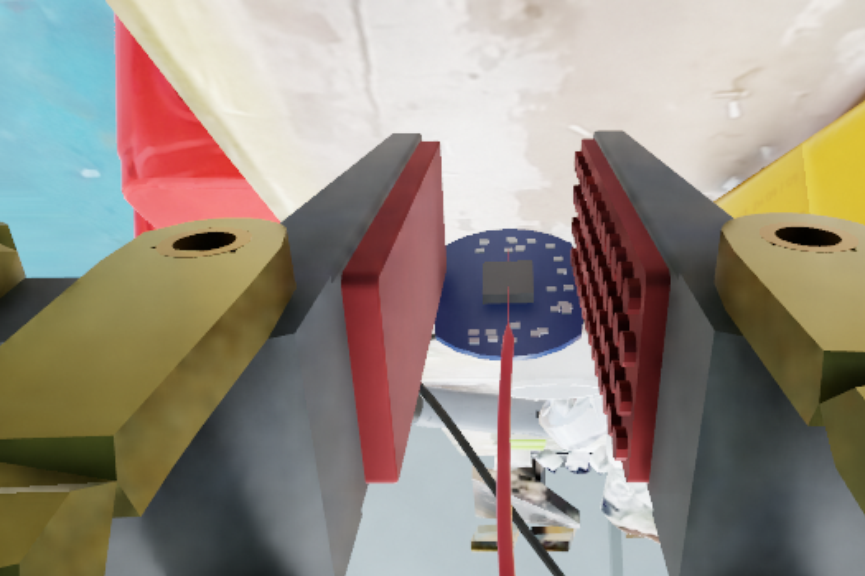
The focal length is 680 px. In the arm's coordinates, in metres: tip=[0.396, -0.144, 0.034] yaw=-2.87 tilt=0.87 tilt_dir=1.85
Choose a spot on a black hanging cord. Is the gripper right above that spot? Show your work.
Black hanging cord: at (473, 456)
Where the gripper would land: (505, 1)
Gap right in the image ≈ -0.019 m
Gap up in the image ≈ -0.253 m
Image right, in the arm's axes = (cos(yaw), sin(yaw)) = (cos(-2.87), sin(-2.87)) = (-0.963, -0.268)
Image up, in the arm's axes = (-sin(yaw), cos(yaw)) = (0.268, -0.963)
Move = gap right × image right + gap up × image up = -0.019 × (-0.963, -0.268) + (-0.253) × (0.268, -0.963) = (-0.050, 0.249) m
Target = tip + move = (0.396, -0.144) + (-0.050, 0.249) = (0.346, 0.105) m
Length of the move = √((-0.050)² + 0.249²) = 0.254 m
Lined up (within 0.02 m)? 0.254 ≥ 0.02, so no
